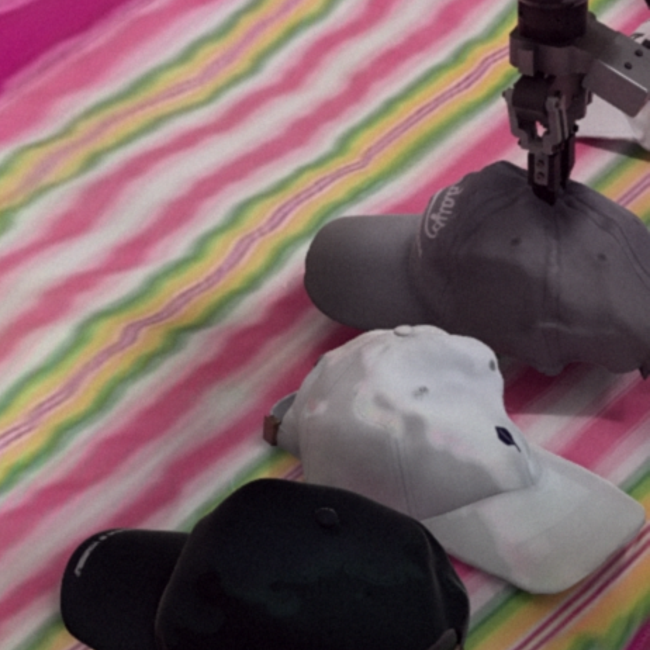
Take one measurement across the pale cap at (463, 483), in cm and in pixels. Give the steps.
Real size ~ 24.3 cm
Edge pixels: (333, 348), (566, 589)
Size in pixels = sqrt((566 - 333)**2 + (589 - 348)**2) = 335 px
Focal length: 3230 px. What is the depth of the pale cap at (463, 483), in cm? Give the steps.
Distance from the camera = focal length * real size / size in pixels = 3230 * 24.3 / 335 = 234.3 cm
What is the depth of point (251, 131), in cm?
269.7
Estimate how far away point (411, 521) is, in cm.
207.4
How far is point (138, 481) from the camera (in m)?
2.292
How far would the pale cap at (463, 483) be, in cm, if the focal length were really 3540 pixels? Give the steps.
Distance from the camera = focal length * real size / size in pixels = 3540 * 24.3 / 335 = 256.8 cm
